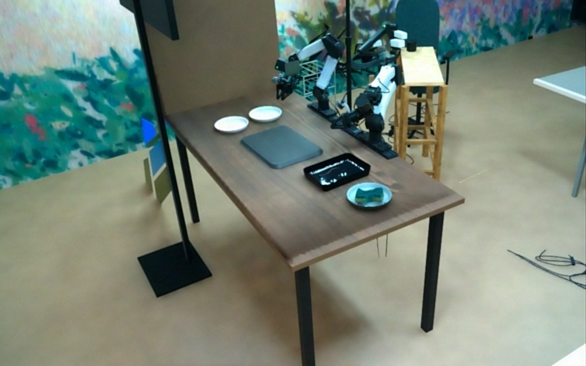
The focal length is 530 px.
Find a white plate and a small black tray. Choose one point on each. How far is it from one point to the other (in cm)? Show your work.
White plate: pixel (257, 114), depth ≈ 308.9 cm
Small black tray: pixel (346, 164), depth ≈ 249.8 cm
Difference in the image plane ≈ 55.6 cm
Depth difference = 308.9 - 249.8 = 59.1 cm
Straight-line distance = √(difference in the image plane² + depth difference²) = √(55.6² + 59.1²) = 81.1 cm
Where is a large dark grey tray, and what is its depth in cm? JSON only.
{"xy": [281, 145], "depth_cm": 269.5}
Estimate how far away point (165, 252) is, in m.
3.251
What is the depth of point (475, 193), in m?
3.624
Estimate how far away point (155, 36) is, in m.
2.969
